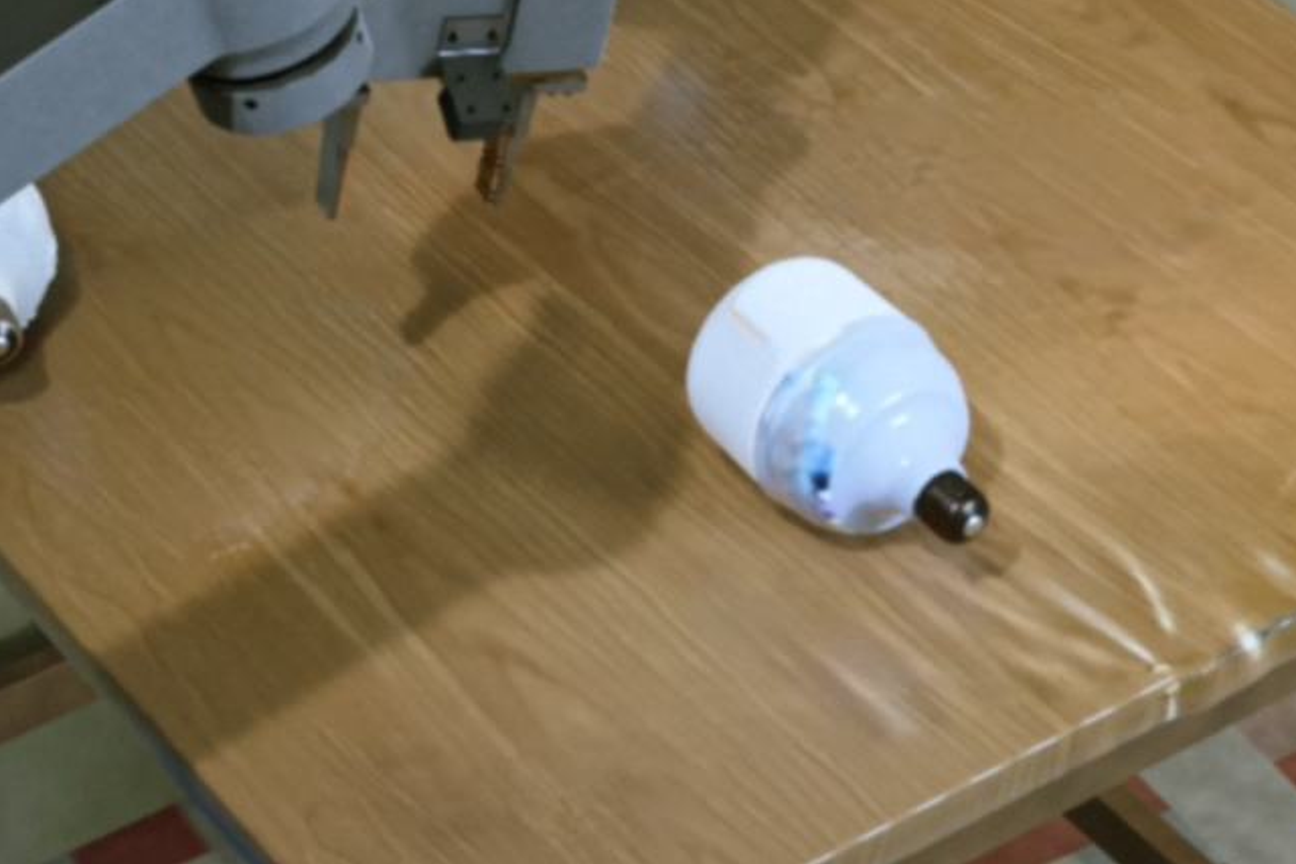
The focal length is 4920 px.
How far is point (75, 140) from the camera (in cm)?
167.3
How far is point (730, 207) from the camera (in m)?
2.316
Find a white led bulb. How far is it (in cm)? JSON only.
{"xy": [839, 363], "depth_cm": 206.1}
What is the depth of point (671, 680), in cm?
203.9
